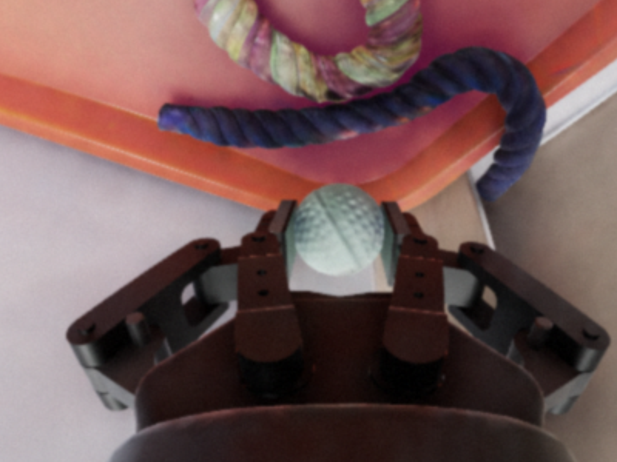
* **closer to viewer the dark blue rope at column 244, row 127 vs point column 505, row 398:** point column 505, row 398
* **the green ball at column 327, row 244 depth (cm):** 13.3
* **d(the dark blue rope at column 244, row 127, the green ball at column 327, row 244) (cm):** 5.9
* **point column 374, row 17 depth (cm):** 9.6
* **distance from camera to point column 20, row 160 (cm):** 12.9
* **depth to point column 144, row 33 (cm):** 11.2
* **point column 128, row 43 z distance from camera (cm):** 11.5
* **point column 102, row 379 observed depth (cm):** 7.0
